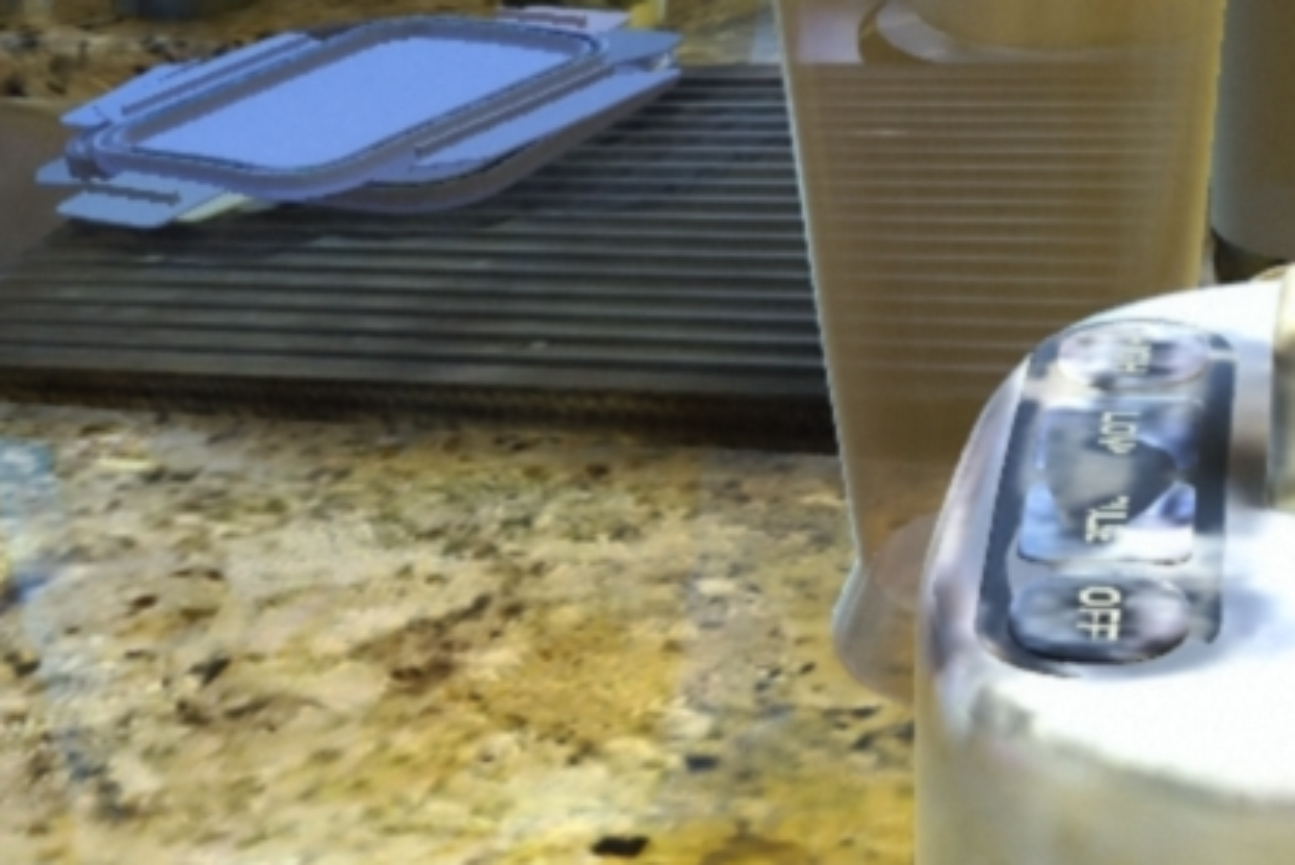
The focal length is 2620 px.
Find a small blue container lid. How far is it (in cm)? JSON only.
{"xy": [307, 104], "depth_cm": 97.0}
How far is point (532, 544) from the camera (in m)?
0.715
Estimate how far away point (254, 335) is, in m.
0.825
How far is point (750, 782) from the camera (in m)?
0.601
